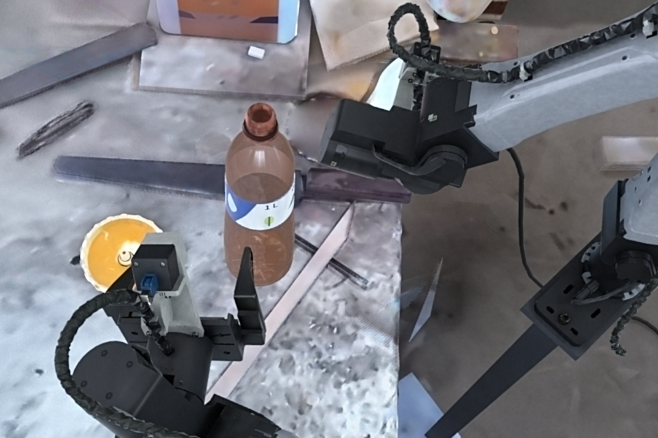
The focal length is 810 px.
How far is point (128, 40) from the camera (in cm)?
104.8
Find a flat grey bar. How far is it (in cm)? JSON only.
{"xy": [97, 57], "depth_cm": 104.3}
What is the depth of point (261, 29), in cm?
103.0
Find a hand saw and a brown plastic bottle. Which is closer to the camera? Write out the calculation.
Hand saw: at (209, 175), depth ≈ 99.3 cm
Brown plastic bottle: at (262, 162), depth ≈ 73.3 cm
Compare the depths: 73.3 < 99.3
Closer to the camera: brown plastic bottle
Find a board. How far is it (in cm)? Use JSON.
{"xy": [277, 65], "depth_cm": 104.5}
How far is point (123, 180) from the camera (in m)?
0.99
